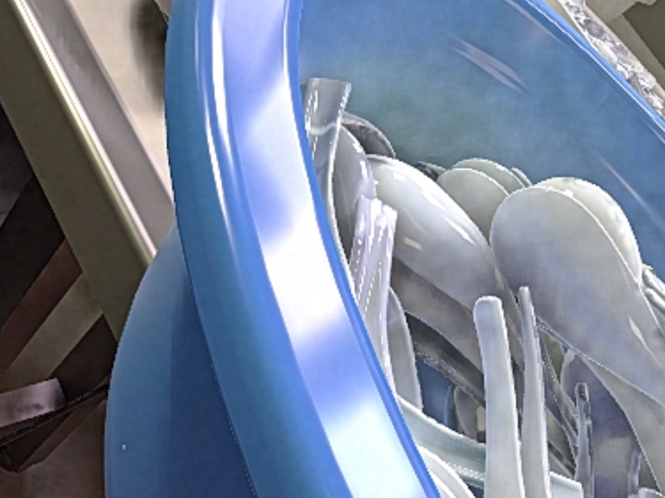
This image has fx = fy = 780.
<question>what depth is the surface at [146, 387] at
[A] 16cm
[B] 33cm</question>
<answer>[A] 16cm</answer>
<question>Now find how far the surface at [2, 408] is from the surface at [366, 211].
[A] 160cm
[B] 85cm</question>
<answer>[B] 85cm</answer>
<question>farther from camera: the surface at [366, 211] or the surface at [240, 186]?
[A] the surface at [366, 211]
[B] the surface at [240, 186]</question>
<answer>[A] the surface at [366, 211]</answer>
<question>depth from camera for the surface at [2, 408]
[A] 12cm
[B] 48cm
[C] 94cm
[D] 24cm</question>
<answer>[C] 94cm</answer>
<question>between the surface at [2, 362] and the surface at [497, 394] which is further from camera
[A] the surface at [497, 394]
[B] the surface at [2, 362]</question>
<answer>[B] the surface at [2, 362]</answer>
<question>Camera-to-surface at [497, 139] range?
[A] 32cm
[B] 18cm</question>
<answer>[A] 32cm</answer>
